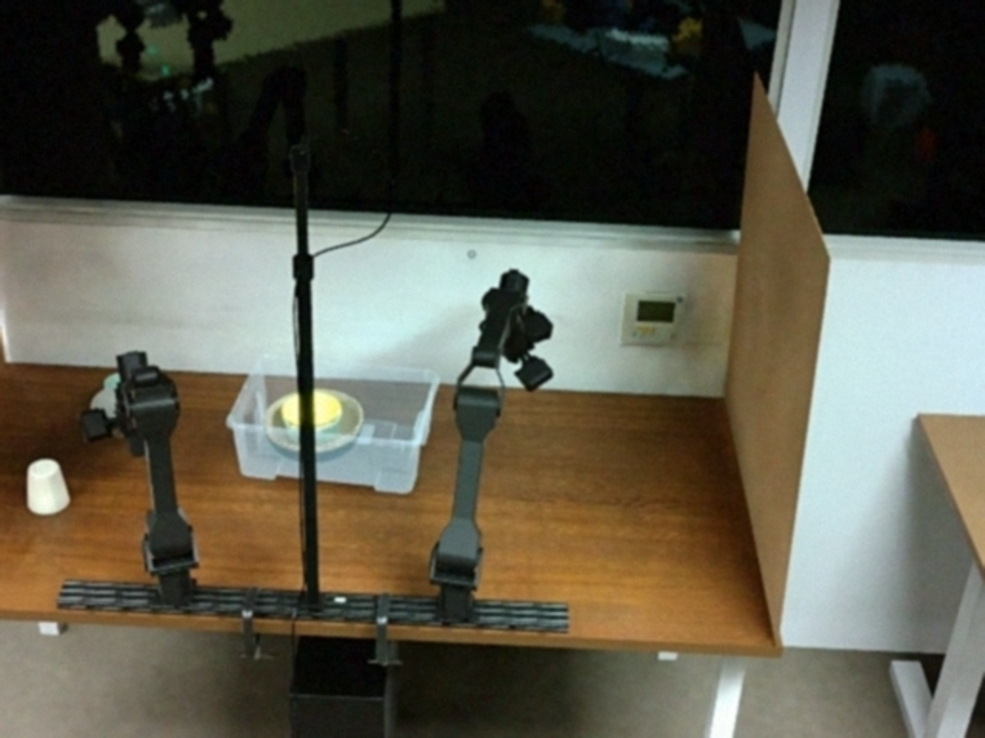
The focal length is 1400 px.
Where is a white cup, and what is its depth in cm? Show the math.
Location: (43, 492)
Edge pixels: (48, 460), (48, 513)
Size in pixels = 513 - 460 = 53 px
Physical size ≈ 10.2 cm
Depth = focal length · physical size / size in pixels = 1400 · 10.2 / 53 = 269.4 cm
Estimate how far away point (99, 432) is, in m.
2.677
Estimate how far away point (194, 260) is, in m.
2.999
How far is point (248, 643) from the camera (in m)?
2.458
